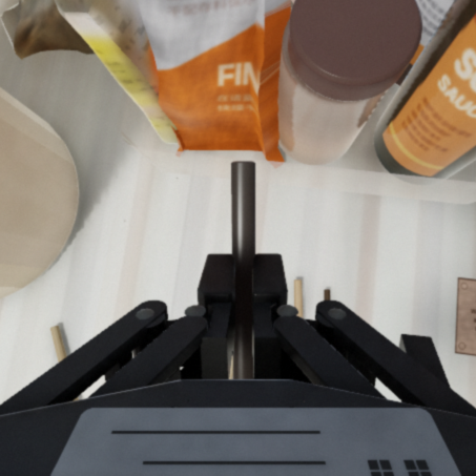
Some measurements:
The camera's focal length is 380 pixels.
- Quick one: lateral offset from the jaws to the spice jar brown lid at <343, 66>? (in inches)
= right by 1.6
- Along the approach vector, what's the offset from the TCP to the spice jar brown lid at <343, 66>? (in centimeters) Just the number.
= 8.0
